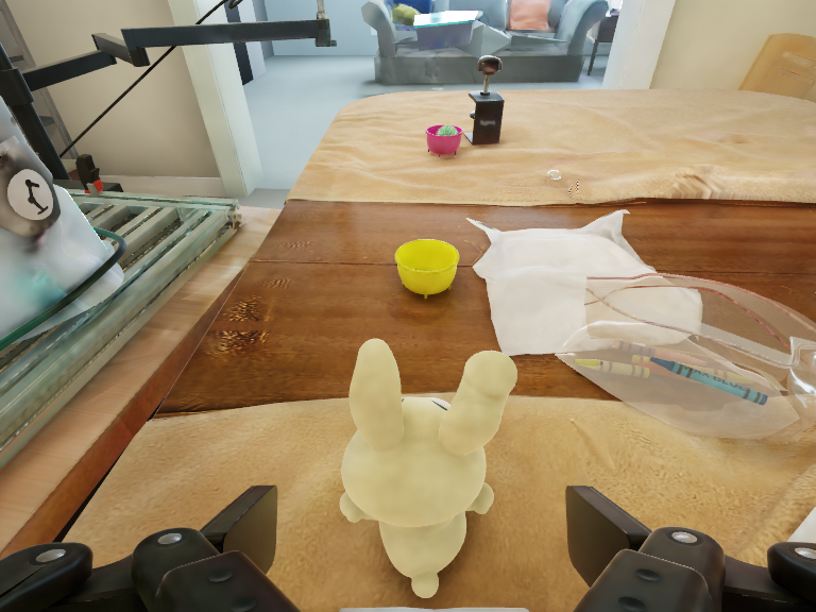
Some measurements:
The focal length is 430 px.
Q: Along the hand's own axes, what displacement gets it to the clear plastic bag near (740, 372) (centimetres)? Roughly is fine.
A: Along the gripper's own axes, the clear plastic bag near (740, 372) is offset from the fingertips by 18 cm to the right, 4 cm up and 10 cm forward.
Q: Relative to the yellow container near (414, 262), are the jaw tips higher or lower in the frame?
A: In the frame, the jaw tips appear lower than the yellow container near (414, 262).
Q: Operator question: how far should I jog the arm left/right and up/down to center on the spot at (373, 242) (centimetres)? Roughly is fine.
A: Getting the TCP in line with the spot at (373, 242) takes 4 cm to the left and 17 cm up.
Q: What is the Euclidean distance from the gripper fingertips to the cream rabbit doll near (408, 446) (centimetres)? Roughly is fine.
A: The distance from the fingertips to the cream rabbit doll near (408, 446) is 3 cm.
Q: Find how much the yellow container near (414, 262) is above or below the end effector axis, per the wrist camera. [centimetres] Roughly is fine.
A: In gripper coordinates, the vertical delta from the gripper's pointing axis to the yellow container near (414, 262) is 14 cm up.
